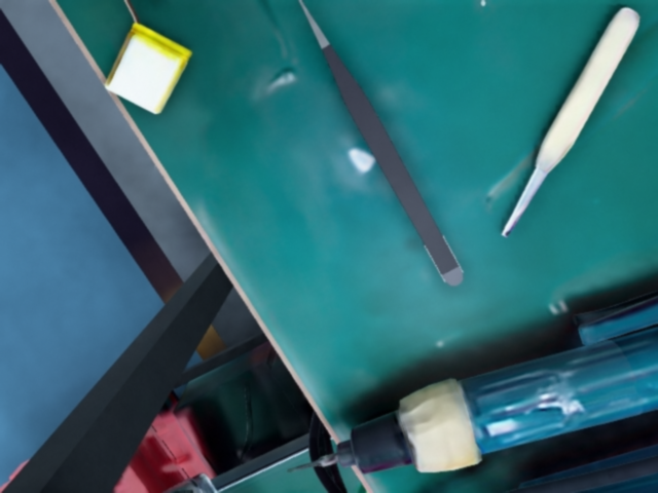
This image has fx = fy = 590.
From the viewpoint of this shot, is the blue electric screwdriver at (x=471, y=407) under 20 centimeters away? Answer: no
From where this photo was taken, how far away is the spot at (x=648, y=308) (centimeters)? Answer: around 23.2 centimeters
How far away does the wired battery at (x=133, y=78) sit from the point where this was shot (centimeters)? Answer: around 23.3 centimeters
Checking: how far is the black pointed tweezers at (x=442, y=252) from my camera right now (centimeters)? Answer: around 24.8 centimeters
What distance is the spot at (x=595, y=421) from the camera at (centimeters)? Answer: around 23.3 centimeters
